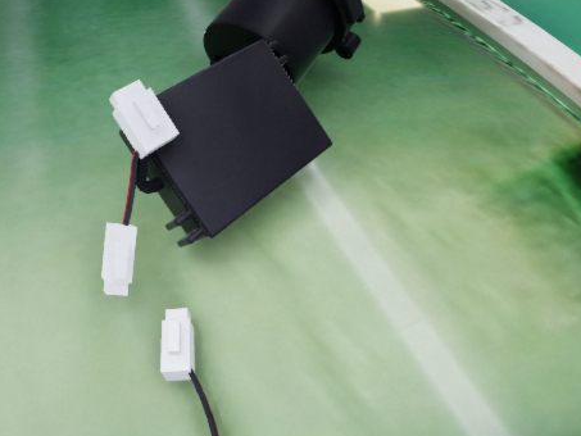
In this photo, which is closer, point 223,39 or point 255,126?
point 255,126

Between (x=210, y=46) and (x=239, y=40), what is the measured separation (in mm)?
24

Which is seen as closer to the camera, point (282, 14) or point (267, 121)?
point (267, 121)

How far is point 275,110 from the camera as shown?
0.692ft

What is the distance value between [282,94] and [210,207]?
6.1 cm

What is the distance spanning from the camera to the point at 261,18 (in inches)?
8.89

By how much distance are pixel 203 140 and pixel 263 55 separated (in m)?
0.050

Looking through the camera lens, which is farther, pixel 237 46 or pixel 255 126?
pixel 237 46

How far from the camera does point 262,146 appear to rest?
20.5 centimetres

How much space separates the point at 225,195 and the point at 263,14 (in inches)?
3.70

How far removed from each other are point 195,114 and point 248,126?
23mm

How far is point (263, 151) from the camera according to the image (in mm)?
205

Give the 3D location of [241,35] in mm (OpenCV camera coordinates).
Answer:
(-24, -86, 229)

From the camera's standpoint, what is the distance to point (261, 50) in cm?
21.2

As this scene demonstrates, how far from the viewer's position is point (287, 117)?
214 millimetres

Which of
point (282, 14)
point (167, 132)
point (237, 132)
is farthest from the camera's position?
point (282, 14)

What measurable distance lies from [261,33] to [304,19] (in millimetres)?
26

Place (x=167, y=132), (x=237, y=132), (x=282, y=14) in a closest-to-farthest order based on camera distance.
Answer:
(x=167, y=132)
(x=237, y=132)
(x=282, y=14)

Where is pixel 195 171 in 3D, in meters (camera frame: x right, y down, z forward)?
(-0.036, -0.017, 0.189)

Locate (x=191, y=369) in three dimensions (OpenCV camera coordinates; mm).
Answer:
(-33, 51, 164)

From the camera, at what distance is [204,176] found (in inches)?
7.49

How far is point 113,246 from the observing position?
0.172 m

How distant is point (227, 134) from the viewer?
0.650 feet
